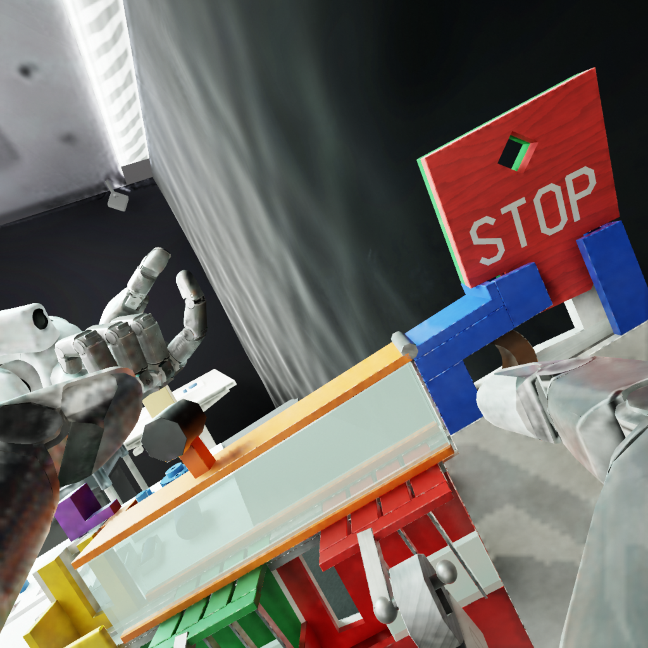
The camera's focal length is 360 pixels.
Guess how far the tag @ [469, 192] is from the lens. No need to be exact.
14 centimeters
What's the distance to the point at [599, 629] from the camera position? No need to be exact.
2 centimeters
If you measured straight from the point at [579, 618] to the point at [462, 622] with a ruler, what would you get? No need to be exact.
14 centimeters
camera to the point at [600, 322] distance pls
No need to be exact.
17 centimeters
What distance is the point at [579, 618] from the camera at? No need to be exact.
2 centimeters
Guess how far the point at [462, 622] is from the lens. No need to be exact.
13 centimeters
